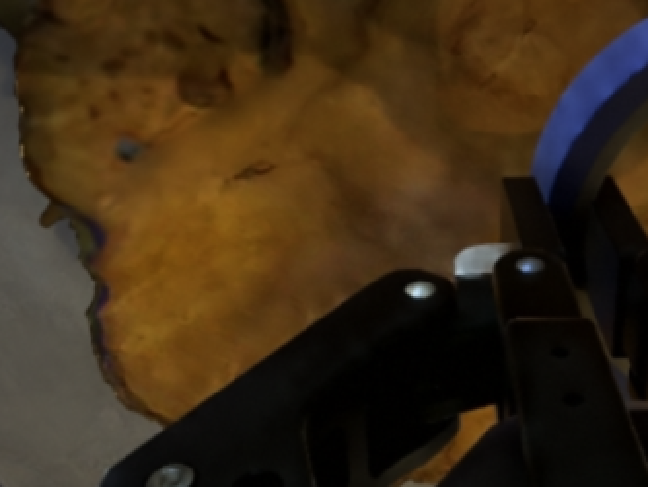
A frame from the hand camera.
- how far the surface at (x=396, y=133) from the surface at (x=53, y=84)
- 9.1 centimetres.
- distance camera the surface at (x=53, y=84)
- 19.3 centimetres.
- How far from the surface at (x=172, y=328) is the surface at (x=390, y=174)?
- 7.6 centimetres.
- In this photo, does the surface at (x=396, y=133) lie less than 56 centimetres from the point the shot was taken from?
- Yep.
